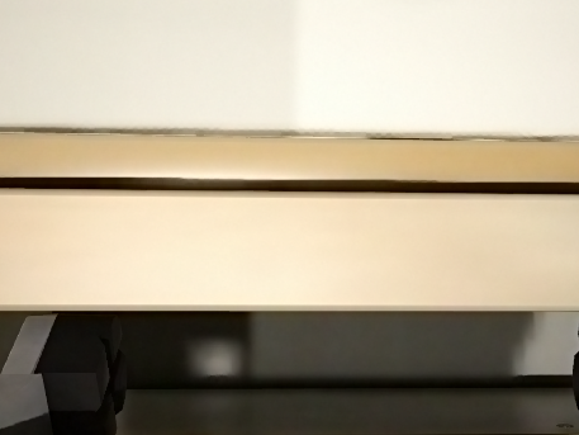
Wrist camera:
From where the picture was taken, the point at [171, 318] is about 572 millimetres away.
Seen from the camera, of the point at [451, 329] and the point at [99, 345] the further one is the point at [451, 329].
The estimated depth of the point at [88, 400] from the camera is 154 millimetres.
The Euclidean distance from the point at [99, 345] to the point at [307, 254] measures 36 millimetres.
The depth of the point at [526, 337] is 578 millimetres.
Between the point at [307, 254] and the point at [550, 23], the nearer to the camera turns out to be the point at [307, 254].
